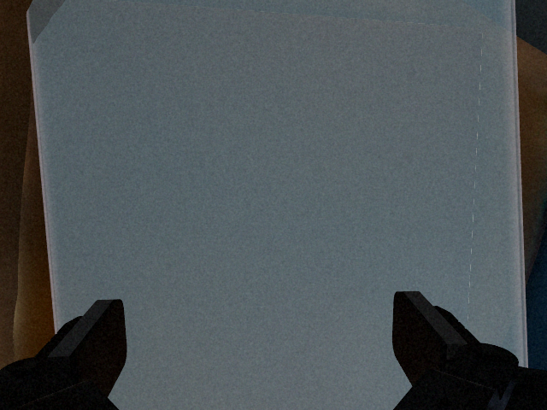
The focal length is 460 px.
nearer the camera, the surface at (76, 358) or the surface at (7, 333) = The surface at (76, 358)
nearer the camera, the surface at (431, 396) or the surface at (112, 310) = The surface at (431, 396)
nearer the camera, the surface at (48, 407) or the surface at (535, 87) = The surface at (48, 407)
Euclidean the surface at (48, 407)–the surface at (76, 358) = 29 mm
camera depth of the surface at (67, 342) = 112 mm
the surface at (67, 342) / the surface at (112, 310) distance = 21 mm
